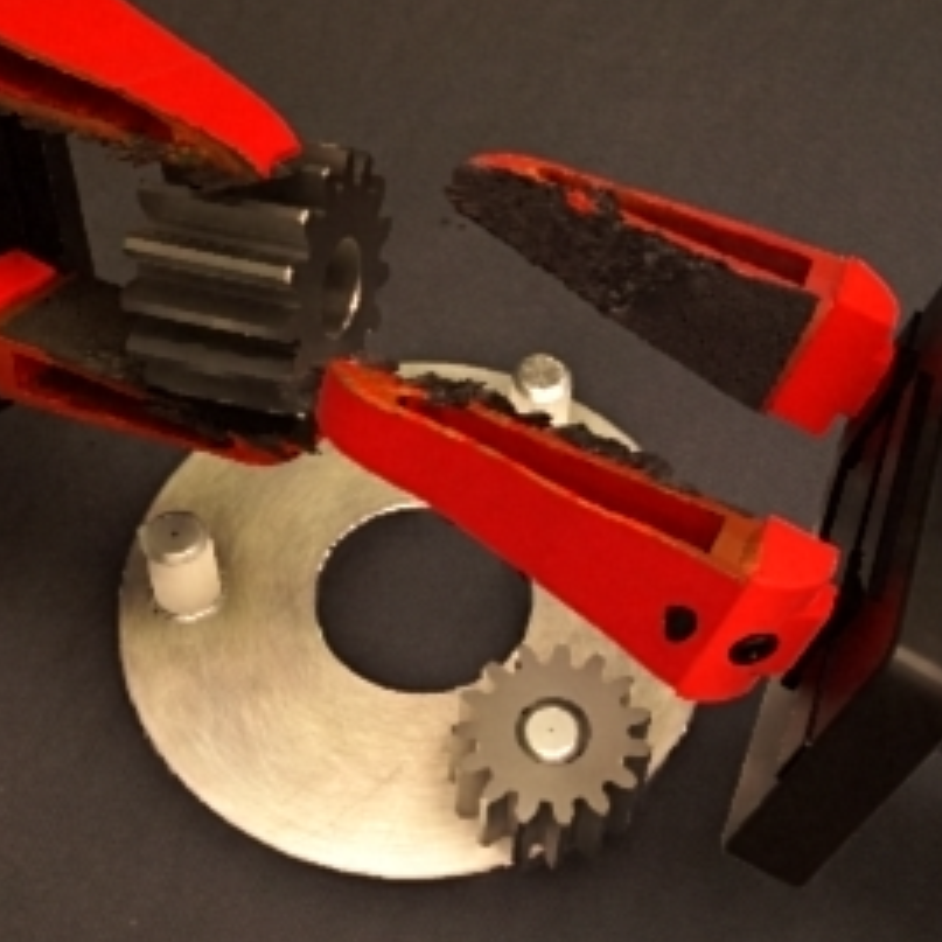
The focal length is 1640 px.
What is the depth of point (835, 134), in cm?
49.7
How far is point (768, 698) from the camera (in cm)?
25.1
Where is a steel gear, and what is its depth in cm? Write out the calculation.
Location: (474, 754)
Opposite edges: (549, 655), (549, 867)
Apparent span = 867 - 655 = 212 px
Physical span ~ 4.5 cm
Distance from the camera = focal length * physical span / apparent span = 1640 * 4.5 / 212 = 34.8 cm
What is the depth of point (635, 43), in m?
0.51
